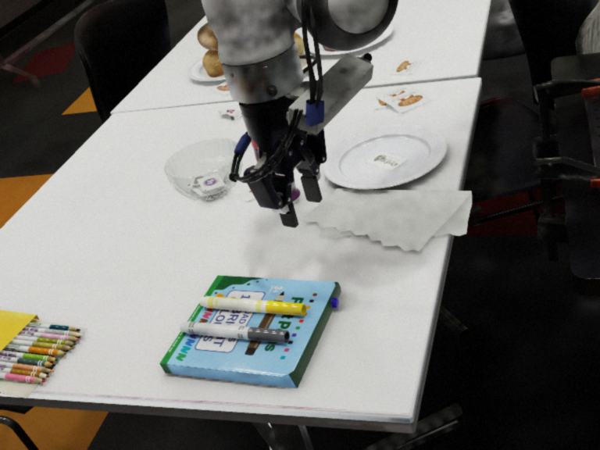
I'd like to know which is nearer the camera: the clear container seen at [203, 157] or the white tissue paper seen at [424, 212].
white tissue paper

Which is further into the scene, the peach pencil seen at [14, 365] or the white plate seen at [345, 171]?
white plate

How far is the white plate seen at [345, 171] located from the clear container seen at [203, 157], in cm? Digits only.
24.6

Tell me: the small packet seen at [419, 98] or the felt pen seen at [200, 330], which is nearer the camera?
felt pen

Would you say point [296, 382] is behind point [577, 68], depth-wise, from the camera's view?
no

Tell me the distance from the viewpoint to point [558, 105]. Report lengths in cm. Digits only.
116.0

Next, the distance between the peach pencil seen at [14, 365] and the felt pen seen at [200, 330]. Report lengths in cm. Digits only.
25.1

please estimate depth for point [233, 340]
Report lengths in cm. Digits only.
86.5

